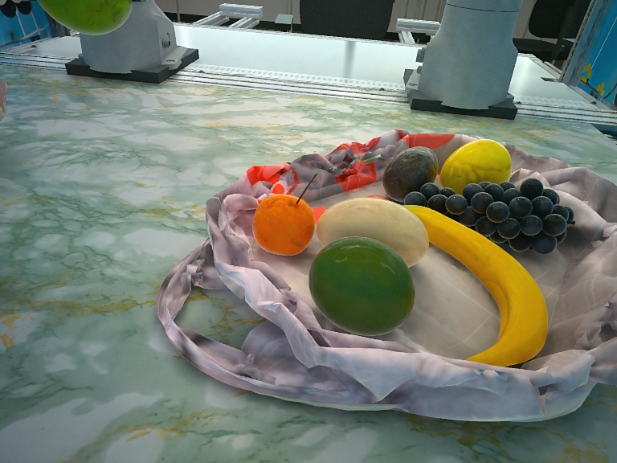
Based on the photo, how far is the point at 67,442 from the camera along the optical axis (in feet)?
0.704

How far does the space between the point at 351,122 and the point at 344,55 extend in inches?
17.65

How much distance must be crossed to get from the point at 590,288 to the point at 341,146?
0.863ft

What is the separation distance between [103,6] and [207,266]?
21.1 cm

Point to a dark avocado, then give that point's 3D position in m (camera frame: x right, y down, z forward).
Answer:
(413, 161), at (0.104, -0.069, 0.406)

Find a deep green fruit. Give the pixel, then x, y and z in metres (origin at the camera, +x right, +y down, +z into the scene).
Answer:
[374, 303], at (0.041, 0.045, 0.255)

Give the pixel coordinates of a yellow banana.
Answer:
(531, 335)

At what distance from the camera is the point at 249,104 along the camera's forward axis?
665 mm

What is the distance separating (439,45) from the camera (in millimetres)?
656

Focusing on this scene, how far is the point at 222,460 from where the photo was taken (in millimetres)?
212

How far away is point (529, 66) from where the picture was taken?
3.353 feet

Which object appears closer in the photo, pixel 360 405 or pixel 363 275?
pixel 360 405

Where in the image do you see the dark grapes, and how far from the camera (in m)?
(494, 202), 0.351 m

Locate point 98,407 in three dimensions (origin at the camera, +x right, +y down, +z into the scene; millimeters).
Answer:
(-119, 100, 231)

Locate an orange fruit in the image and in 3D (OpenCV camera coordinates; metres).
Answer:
(286, 213), at (-0.017, -0.014, 0.322)

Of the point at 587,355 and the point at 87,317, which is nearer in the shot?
the point at 587,355

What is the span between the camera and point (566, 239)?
37.8 cm

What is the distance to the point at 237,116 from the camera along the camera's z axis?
62.0cm

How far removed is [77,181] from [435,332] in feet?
1.269

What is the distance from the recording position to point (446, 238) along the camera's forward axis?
35.3 cm

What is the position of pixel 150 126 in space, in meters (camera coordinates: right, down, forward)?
(-0.220, -0.146, 0.567)
